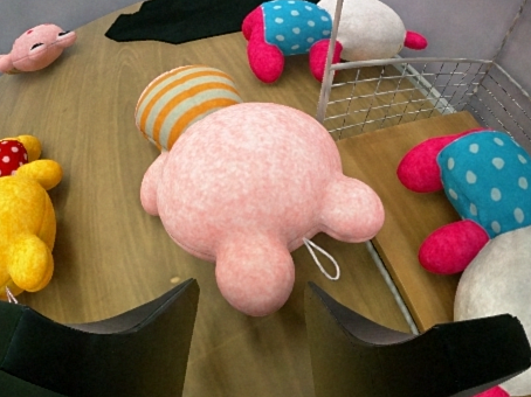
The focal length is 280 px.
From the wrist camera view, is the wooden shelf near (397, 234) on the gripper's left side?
nope
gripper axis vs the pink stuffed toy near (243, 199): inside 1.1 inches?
nope
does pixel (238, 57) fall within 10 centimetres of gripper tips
nope
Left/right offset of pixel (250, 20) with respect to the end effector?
left 1.0 centimetres
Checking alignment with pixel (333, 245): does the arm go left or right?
right
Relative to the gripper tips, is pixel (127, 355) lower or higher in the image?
lower
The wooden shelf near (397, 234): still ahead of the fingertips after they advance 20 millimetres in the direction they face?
yep
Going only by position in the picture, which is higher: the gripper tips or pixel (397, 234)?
pixel (397, 234)
